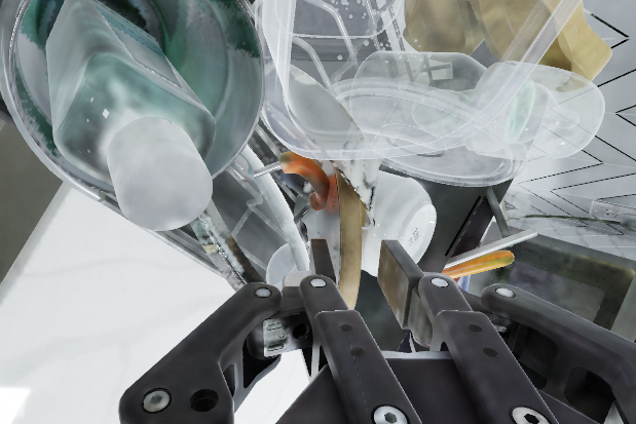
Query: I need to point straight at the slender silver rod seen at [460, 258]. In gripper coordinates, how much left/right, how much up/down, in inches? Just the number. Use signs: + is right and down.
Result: 5.1, 2.8
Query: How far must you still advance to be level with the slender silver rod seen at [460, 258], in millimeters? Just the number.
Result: 146
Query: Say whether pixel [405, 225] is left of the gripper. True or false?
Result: False.
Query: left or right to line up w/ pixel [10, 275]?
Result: left
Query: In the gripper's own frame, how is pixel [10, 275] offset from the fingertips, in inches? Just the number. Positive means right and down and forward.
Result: -8.2, 1.7, 2.4
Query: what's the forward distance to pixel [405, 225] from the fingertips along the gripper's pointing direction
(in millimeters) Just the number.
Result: 88
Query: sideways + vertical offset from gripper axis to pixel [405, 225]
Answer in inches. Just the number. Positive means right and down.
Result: 2.2, 0.7
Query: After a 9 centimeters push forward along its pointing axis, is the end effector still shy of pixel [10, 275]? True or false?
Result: False.
